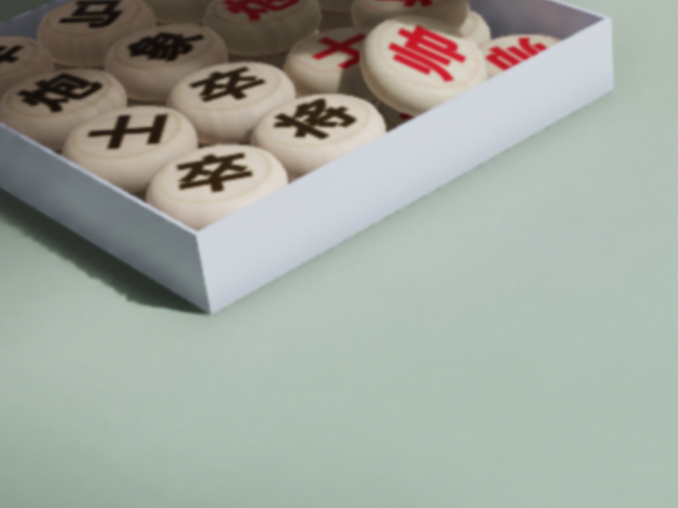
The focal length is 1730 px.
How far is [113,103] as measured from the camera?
1.187ft

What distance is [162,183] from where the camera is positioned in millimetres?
327

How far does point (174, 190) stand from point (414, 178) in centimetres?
5.0

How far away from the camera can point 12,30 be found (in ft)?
1.32

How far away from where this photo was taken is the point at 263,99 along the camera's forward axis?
352mm

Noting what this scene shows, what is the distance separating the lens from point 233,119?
0.35 m

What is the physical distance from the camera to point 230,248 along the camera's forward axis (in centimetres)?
31.7

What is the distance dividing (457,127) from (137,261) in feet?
0.23

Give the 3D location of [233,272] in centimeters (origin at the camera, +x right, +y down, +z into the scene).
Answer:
(-1.9, 0.3, 32.0)

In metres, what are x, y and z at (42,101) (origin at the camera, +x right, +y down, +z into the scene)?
(-0.061, -0.032, 0.363)

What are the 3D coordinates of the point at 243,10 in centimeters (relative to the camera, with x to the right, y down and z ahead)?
(-2.1, -5.5, 39.0)

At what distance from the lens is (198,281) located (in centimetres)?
31.8

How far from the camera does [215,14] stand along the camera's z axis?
0.39 m

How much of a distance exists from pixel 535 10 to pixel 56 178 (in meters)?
0.11

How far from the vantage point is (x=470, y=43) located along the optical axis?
1.173 ft
